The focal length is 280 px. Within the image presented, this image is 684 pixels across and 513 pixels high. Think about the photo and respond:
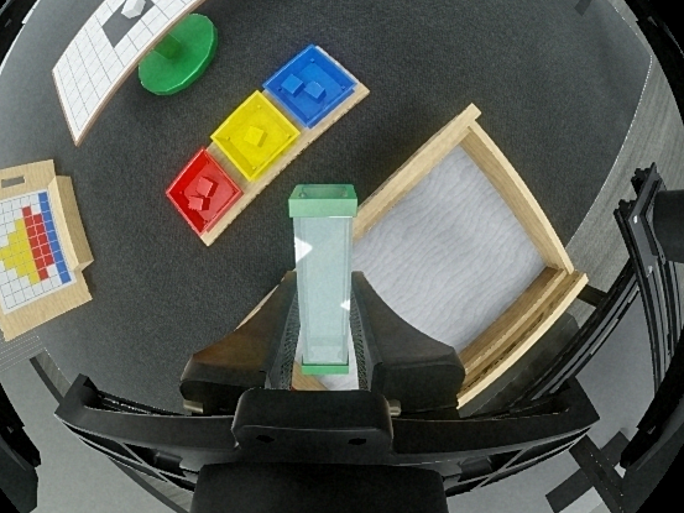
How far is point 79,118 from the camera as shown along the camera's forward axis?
0.14 meters

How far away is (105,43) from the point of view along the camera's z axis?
4.98 inches

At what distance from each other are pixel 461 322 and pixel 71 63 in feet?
1.44

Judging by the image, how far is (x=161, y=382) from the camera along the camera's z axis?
0.972 ft

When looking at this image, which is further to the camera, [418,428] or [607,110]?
[607,110]

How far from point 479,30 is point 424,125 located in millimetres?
142

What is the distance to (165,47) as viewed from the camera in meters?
0.18

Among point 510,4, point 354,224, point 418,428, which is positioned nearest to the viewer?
point 418,428

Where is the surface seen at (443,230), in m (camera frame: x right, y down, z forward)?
(0.075, -0.019, 0.197)

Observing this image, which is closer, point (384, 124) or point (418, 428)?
point (418, 428)

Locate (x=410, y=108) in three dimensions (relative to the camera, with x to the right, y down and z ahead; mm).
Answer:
(64, -135, 226)

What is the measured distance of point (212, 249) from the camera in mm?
258

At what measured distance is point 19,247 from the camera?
177 mm

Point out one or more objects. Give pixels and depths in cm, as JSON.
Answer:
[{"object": "red dish", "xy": [198, 221], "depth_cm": 23.5}, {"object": "yellow dish", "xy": [278, 124], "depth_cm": 22.0}, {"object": "blue dish", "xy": [308, 63], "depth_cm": 20.9}, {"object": "lid", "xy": [45, 291], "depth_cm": 20.3}, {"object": "transparent rectangular tube", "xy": [328, 305], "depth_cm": 11.2}]

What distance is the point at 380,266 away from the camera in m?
0.20

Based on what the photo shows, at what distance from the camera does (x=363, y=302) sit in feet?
0.32

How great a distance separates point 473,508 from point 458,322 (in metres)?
0.51

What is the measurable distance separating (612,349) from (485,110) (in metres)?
0.42
